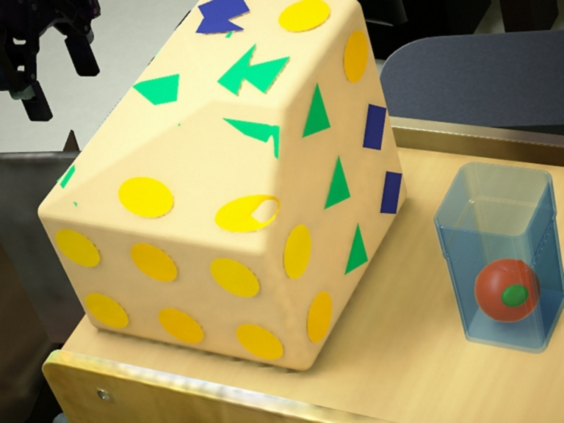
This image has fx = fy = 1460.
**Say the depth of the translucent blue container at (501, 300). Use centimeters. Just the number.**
90.1

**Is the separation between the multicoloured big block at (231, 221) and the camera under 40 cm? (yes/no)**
no

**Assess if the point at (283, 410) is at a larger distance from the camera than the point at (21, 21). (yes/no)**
no

